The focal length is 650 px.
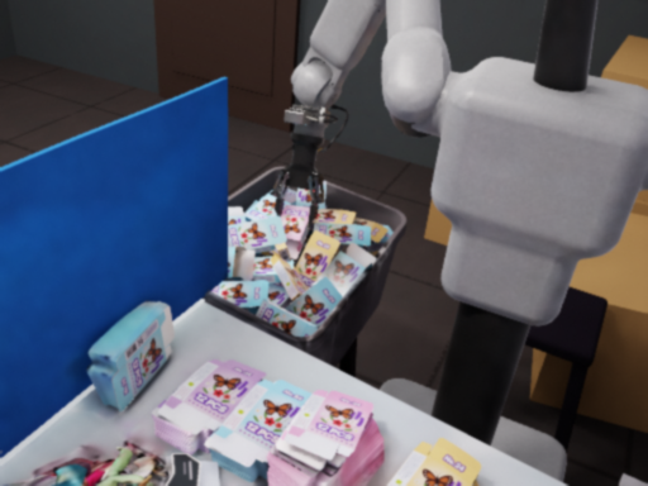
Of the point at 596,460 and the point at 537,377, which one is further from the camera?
the point at 537,377

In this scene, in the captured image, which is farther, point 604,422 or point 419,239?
point 419,239

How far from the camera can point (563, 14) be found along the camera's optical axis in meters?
0.839

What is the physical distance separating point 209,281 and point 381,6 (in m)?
0.589

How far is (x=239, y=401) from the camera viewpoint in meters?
0.891

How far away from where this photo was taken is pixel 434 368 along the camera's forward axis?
211.9 cm

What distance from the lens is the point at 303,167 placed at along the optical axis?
133.4 centimetres

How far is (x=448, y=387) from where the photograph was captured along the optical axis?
48.21 inches

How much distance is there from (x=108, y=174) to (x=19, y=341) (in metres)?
0.234

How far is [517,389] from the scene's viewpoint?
2071 mm

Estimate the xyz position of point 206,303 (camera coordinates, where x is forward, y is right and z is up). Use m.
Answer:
(1.137, -0.205, -0.105)

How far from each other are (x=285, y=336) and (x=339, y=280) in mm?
214

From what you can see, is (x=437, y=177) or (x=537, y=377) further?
(x=537, y=377)

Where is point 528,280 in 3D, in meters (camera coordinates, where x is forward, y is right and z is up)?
(1.015, 0.320, -0.058)

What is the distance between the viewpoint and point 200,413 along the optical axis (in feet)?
2.854

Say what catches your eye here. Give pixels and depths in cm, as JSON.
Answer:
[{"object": "light blue box", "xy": [136, 363], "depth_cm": 92.6}, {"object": "flattened purple cartons", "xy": [201, 404], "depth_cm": 88.0}, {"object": "black bin", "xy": [336, 346], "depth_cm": 127.1}]

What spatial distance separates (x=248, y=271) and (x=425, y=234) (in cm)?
164.6

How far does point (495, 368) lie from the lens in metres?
1.151
